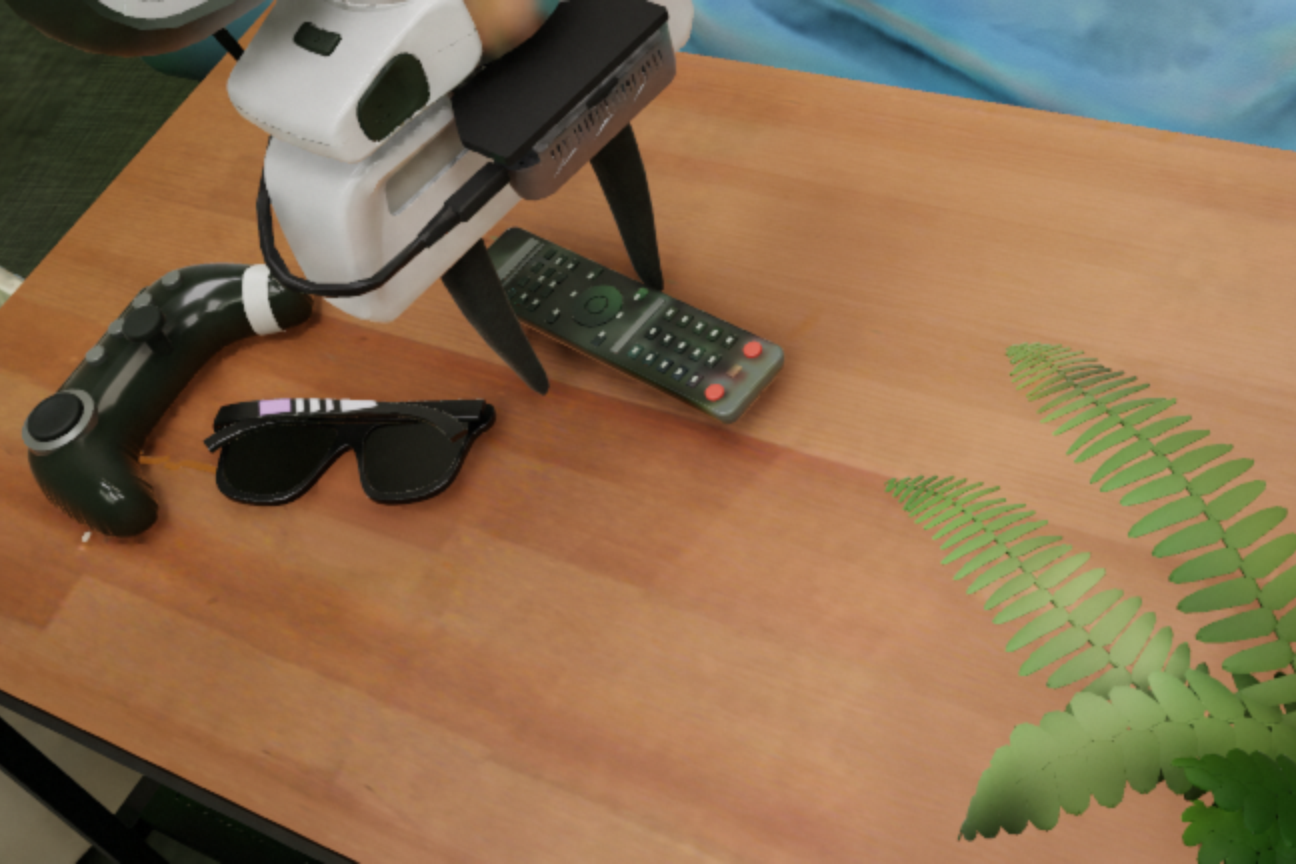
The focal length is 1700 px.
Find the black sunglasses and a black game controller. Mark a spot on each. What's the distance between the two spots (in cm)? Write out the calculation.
Black sunglasses: at (285, 463), depth ≈ 79.8 cm
Black game controller: at (75, 421), depth ≈ 80.2 cm
Gap across the image ≈ 10.2 cm
Depth gap = 80.2 - 79.8 = 0.4 cm
Straight-line distance = √(gap across the image² + depth gap²) = √(10.2² + 0.4²) = 10.2 cm
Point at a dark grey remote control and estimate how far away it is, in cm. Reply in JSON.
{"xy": [677, 369], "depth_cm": 75.1}
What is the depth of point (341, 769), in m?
0.689
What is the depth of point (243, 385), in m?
0.844
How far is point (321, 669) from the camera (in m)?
0.723
